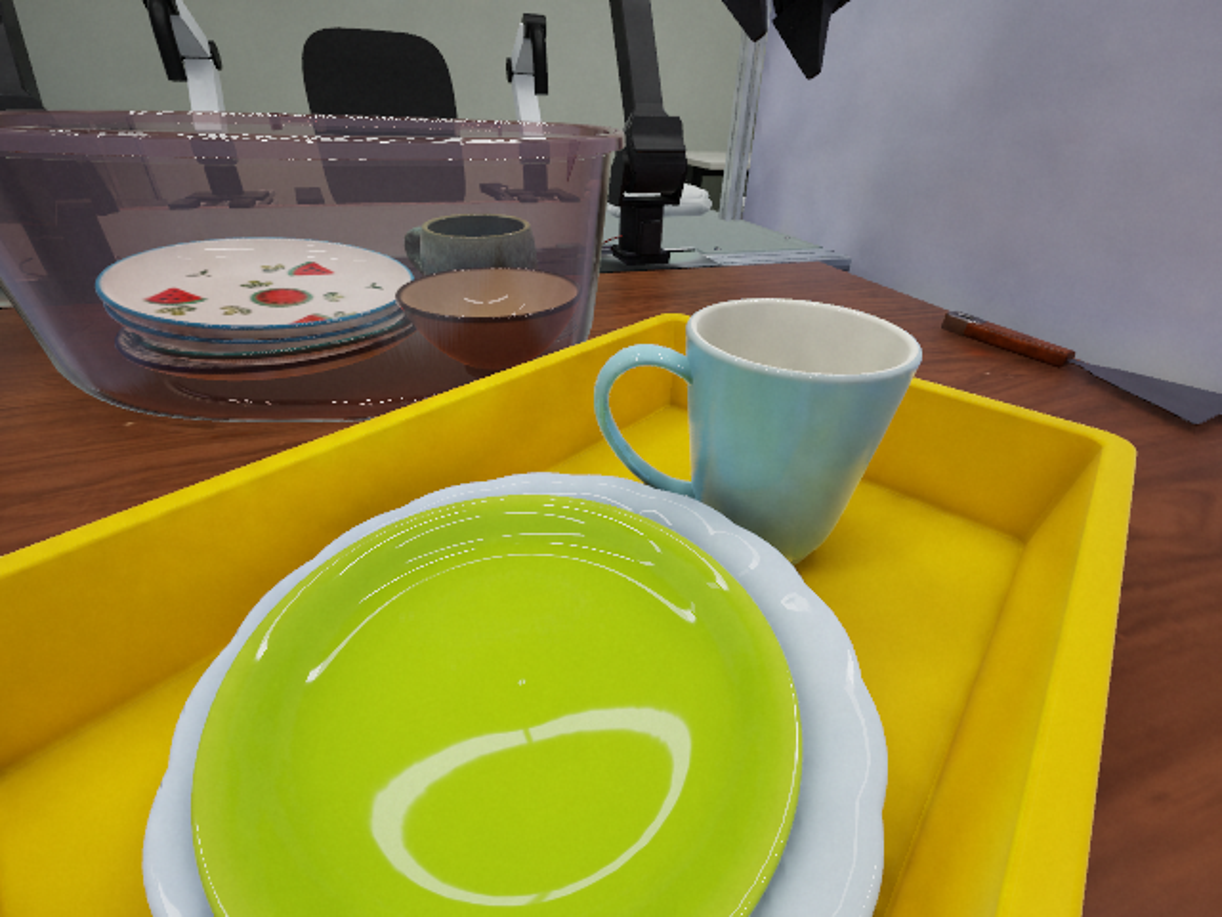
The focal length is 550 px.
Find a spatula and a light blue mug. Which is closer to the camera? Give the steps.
Spatula: at (1196, 405), depth ≈ 39.4 cm
Light blue mug: at (791, 383), depth ≈ 17.8 cm
Comparison: 17.8 < 39.4
Answer: light blue mug
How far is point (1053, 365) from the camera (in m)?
0.465
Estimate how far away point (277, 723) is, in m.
0.144
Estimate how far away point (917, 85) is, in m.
0.654
